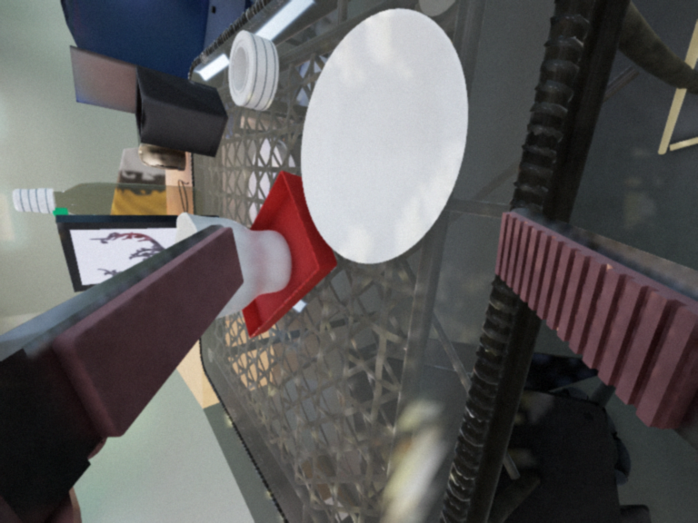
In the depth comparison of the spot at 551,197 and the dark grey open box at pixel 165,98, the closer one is the spot at 551,197.
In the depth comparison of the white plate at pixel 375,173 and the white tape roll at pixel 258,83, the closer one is the white plate.
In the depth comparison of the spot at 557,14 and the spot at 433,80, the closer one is the spot at 557,14.
